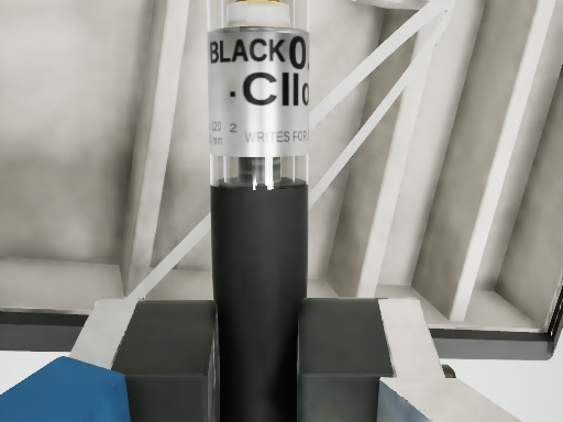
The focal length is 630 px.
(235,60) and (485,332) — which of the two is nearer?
(235,60)

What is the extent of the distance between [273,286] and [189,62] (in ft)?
0.301

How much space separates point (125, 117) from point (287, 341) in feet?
0.302

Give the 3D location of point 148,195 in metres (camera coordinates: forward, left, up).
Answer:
(0.137, 0.029, 0.003)

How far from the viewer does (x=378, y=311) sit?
73 mm

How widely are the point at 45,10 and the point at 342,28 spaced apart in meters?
0.070

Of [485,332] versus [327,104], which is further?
[485,332]

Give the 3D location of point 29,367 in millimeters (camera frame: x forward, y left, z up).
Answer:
(244, 97, -60)

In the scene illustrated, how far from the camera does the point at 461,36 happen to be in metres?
0.168

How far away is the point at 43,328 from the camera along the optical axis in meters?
0.128

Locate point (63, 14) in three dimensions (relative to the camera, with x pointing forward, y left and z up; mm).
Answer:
(139, 48, 43)

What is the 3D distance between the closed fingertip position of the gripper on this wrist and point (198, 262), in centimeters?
8.6

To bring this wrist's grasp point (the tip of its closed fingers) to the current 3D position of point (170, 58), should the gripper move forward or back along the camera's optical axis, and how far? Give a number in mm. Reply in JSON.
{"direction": "forward", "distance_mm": 48}

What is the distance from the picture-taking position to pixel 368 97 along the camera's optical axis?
0.164m

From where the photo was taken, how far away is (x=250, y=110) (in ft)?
0.226

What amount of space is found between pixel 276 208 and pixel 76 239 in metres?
0.098

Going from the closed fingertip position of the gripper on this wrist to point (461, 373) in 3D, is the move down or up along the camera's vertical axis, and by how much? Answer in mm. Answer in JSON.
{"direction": "down", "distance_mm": 62}

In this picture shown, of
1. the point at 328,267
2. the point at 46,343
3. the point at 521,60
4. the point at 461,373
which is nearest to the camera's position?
the point at 46,343

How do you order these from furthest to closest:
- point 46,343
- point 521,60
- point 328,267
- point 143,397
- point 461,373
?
1. point 461,373
2. point 328,267
3. point 521,60
4. point 46,343
5. point 143,397

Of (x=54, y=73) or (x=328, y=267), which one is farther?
(x=328, y=267)

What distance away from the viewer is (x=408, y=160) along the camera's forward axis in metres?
0.175

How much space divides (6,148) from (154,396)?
101mm

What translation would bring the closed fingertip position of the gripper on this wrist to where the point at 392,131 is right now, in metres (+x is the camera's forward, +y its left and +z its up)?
(0.068, -0.029, 0.036)

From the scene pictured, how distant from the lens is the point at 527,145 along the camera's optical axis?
0.605 feet

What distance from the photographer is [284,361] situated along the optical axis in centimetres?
7.5

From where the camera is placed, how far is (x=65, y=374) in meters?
0.062

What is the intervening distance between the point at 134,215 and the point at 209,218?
0.020 metres
